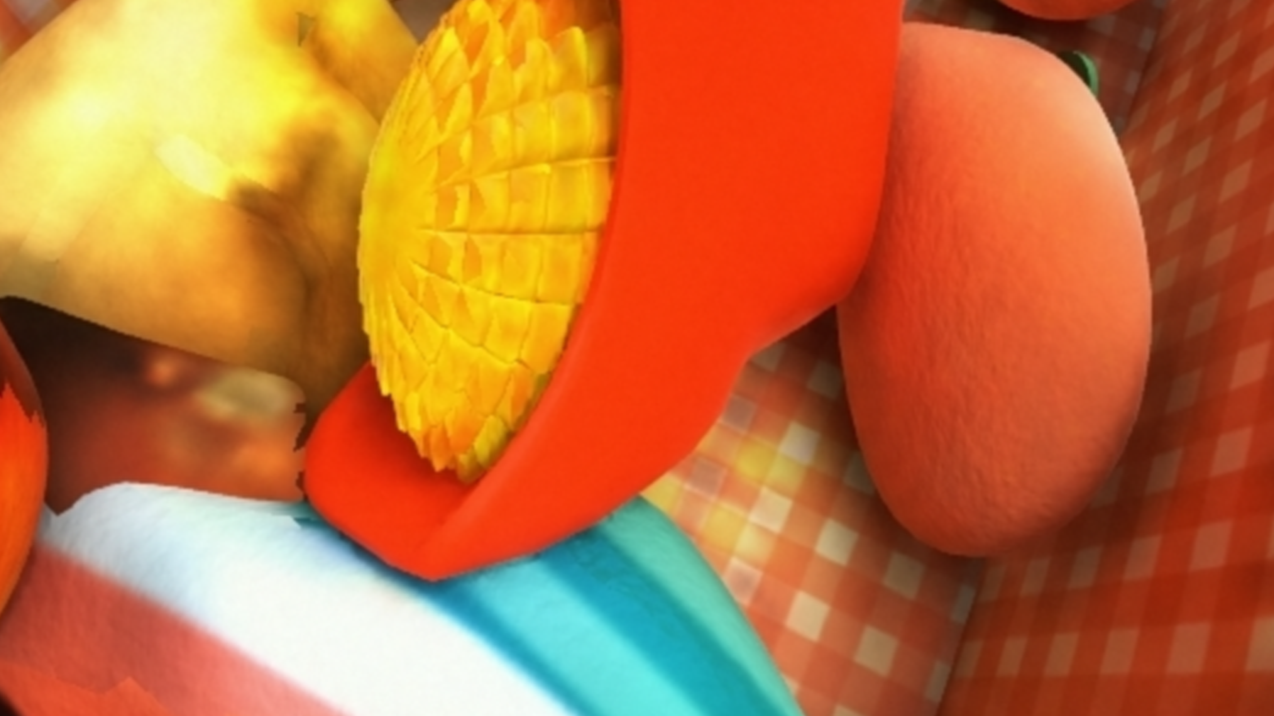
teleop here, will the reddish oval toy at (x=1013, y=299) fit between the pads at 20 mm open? No.
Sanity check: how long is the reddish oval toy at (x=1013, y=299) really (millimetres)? 63 mm.
